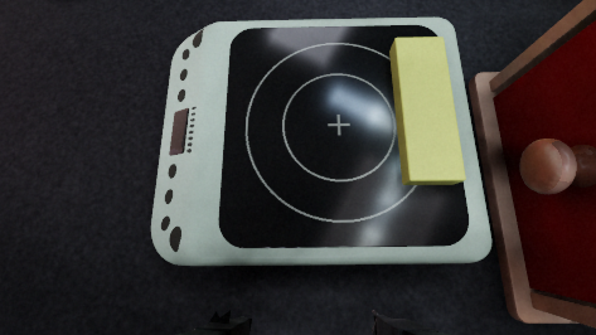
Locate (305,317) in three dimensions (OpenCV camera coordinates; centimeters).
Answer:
(0.4, 8.5, 15.5)

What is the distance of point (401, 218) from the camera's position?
0.133 meters

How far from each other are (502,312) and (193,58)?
0.232 metres

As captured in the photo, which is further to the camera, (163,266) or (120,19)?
(120,19)

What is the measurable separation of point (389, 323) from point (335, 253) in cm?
3.6

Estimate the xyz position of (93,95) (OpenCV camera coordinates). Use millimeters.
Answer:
(-143, -51, 196)

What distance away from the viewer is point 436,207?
134 mm

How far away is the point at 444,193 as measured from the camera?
0.135 meters

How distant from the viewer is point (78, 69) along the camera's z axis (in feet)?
0.661

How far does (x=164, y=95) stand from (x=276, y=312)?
0.160 meters

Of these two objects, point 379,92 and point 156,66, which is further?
point 156,66

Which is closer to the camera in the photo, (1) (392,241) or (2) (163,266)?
(1) (392,241)

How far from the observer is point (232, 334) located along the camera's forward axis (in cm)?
9.9

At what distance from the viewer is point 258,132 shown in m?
0.148

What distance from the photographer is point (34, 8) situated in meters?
0.217

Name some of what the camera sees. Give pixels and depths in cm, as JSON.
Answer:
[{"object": "yellow block", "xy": [412, 58], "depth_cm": 14.1}]

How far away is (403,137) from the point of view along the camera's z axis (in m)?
0.133

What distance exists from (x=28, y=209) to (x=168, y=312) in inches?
4.43
